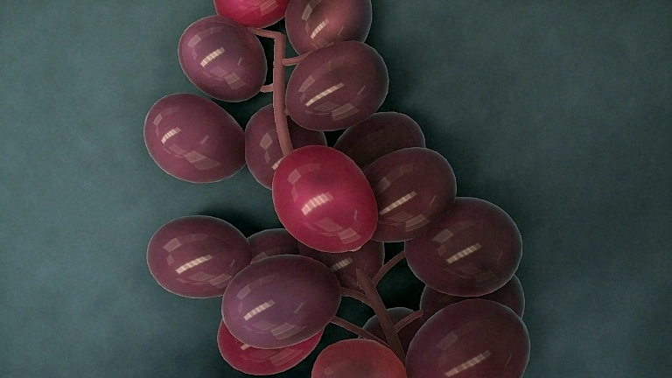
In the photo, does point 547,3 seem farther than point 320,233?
Yes

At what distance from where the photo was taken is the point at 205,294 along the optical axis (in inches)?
5.96

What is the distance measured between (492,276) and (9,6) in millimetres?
126

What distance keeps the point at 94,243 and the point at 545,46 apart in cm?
11.5

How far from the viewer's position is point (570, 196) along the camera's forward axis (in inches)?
6.42

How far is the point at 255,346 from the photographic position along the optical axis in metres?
0.135

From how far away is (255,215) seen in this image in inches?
6.63

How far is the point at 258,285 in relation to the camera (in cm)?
13.2

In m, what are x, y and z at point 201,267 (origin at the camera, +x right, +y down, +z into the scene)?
(-0.028, 0.016, 0.147)

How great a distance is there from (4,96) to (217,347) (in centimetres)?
7.8

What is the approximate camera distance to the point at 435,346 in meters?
0.126

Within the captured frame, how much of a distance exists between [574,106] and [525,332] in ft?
0.194

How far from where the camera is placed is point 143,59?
166mm

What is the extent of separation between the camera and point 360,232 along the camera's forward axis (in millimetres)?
132

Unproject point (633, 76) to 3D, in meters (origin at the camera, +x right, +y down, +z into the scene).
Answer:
(0.066, -0.025, 0.159)
